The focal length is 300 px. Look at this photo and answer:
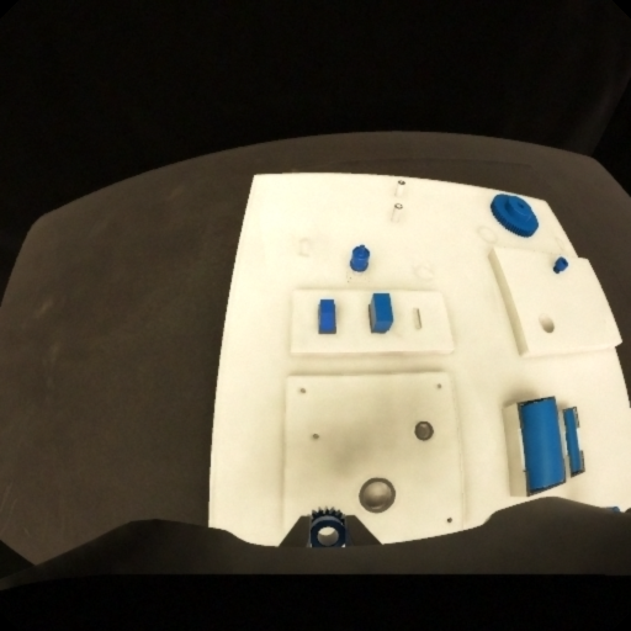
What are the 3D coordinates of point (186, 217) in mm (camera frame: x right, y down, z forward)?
(-134, -102, 280)

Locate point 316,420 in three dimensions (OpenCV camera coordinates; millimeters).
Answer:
(0, 64, 174)

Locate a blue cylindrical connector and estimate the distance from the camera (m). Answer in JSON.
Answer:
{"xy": [358, 265], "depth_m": 0.218}

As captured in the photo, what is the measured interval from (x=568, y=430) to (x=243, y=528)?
24.2 cm

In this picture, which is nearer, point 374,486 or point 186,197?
point 374,486

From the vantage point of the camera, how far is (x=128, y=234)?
273 mm

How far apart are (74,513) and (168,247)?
0.26 metres

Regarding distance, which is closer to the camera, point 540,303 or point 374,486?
point 374,486

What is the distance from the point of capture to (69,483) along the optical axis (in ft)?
0.50

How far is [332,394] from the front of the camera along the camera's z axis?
0.596 ft

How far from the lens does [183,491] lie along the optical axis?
162mm

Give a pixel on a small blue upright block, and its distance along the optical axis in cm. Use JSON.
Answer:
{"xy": [323, 307], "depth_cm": 19.2}

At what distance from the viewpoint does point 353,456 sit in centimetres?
16.3

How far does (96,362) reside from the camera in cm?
20.4

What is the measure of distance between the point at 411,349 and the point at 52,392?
305 mm

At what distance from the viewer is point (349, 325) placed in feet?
0.67

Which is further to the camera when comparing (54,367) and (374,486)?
(54,367)

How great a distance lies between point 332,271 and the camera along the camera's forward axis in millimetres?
237

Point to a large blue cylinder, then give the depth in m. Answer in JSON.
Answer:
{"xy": [542, 460], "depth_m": 0.136}

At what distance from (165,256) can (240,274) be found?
86mm
